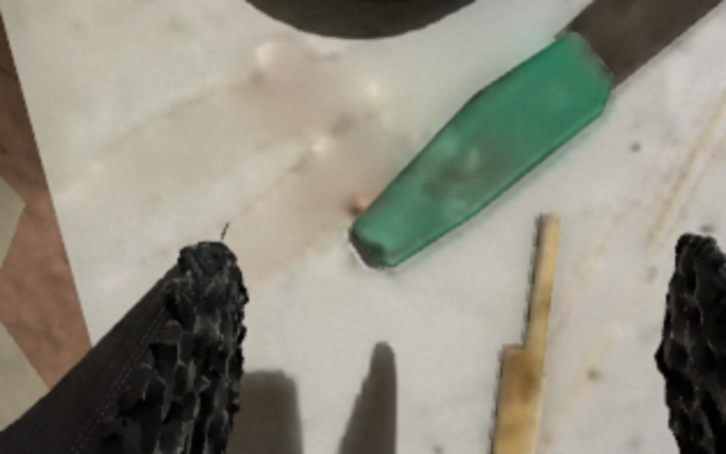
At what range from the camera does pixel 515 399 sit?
0.255m

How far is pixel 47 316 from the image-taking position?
445 millimetres

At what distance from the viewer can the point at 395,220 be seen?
0.767 ft

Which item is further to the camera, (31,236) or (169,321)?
(31,236)

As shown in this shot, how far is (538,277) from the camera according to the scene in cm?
24.3

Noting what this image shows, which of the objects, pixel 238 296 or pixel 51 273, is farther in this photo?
pixel 51 273

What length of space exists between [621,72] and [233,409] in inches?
6.68

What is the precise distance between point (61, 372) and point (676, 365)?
422 millimetres

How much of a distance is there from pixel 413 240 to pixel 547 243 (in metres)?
0.043

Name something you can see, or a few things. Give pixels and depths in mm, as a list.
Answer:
- notched wooden stick (519,441): 259 mm
- green handled scraper (469,150): 226 mm

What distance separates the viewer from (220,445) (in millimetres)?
95

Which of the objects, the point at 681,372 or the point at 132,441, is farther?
the point at 681,372

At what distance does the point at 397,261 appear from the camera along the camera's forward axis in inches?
9.38

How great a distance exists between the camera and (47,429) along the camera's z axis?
0.206 ft

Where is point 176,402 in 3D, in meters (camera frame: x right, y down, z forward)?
(-0.018, 0.017, 0.077)

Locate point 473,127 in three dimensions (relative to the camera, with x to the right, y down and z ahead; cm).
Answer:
(3.3, -2.9, 22.4)

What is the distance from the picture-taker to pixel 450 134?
225 millimetres

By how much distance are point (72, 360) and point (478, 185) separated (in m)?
0.313
